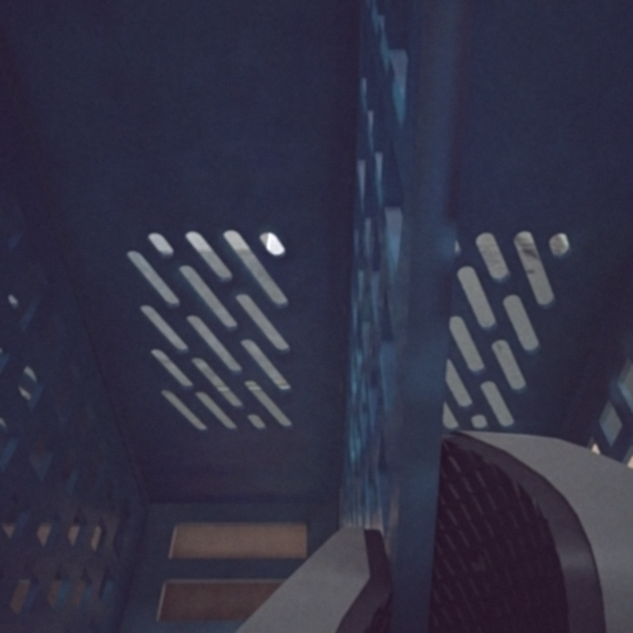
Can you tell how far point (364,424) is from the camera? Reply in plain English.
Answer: Looks like 0.128 meters.
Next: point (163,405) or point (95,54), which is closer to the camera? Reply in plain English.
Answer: Pretty sure it's point (95,54).
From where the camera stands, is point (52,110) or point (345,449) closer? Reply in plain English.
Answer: Point (52,110), I think.
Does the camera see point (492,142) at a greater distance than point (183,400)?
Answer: No
